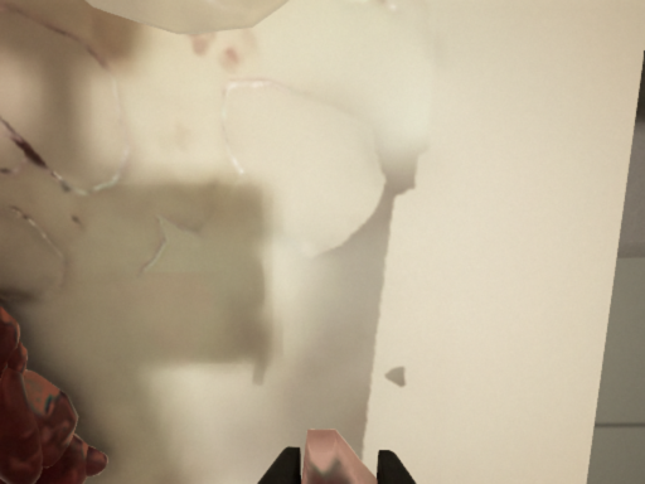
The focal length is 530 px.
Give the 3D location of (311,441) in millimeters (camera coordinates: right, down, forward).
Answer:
(-2, 38, 99)

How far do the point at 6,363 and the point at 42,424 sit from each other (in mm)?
26

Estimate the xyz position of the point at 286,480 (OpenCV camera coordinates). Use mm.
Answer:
(-6, 40, 88)

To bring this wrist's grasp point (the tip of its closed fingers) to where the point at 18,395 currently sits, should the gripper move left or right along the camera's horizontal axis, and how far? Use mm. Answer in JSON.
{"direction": "left", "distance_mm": 113}

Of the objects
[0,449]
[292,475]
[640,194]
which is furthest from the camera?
[640,194]

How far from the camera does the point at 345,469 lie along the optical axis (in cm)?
9.8

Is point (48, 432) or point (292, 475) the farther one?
point (48, 432)

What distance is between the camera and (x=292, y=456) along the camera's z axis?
99 mm

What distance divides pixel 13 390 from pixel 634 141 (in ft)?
2.533

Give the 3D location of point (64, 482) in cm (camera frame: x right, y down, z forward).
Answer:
(-9.9, 9.2, 20.2)

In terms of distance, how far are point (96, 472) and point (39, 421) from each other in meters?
0.035

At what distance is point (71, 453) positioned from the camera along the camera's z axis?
206mm

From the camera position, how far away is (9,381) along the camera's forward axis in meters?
0.191

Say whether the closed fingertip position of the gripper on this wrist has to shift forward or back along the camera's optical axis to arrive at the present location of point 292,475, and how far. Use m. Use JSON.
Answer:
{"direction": "back", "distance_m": 0.017}

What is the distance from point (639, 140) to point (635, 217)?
0.358 feet

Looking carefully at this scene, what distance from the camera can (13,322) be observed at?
7.75 inches

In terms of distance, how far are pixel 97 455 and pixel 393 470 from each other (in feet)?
0.541

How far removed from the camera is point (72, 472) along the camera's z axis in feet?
0.669

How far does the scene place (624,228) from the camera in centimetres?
75.4

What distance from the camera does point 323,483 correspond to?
0.319 ft

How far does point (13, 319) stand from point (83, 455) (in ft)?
0.200

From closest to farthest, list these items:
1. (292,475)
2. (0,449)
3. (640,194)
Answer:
(292,475) → (0,449) → (640,194)

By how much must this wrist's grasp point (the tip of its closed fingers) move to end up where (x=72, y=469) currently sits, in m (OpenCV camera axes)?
(-0.100, 0.041, 0.096)

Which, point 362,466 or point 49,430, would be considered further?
point 49,430

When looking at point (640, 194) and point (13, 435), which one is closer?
point (13, 435)

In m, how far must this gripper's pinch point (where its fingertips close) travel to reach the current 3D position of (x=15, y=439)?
0.138

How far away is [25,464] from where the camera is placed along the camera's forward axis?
0.617 ft
